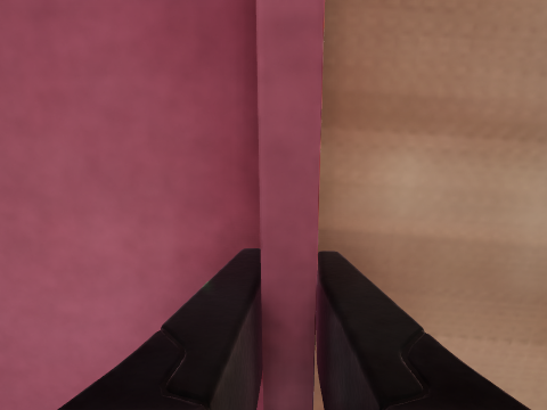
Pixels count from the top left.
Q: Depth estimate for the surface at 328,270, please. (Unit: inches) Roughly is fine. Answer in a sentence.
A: The camera is separated from the surface at 328,270 by 4 in.
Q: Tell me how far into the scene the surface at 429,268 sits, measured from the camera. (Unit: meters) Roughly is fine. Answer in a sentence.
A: The distance from the camera to the surface at 429,268 is 0.14 m.
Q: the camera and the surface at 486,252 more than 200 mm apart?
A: No.
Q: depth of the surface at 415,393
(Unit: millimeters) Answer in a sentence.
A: The estimated depth of the surface at 415,393 from the camera is 68 mm.
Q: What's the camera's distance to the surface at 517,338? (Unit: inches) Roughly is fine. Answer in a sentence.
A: The z-distance from the camera to the surface at 517,338 is 6 in.
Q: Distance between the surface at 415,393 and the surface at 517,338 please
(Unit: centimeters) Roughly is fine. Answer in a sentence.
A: The actual distance between the surface at 415,393 and the surface at 517,338 is close to 9 cm.
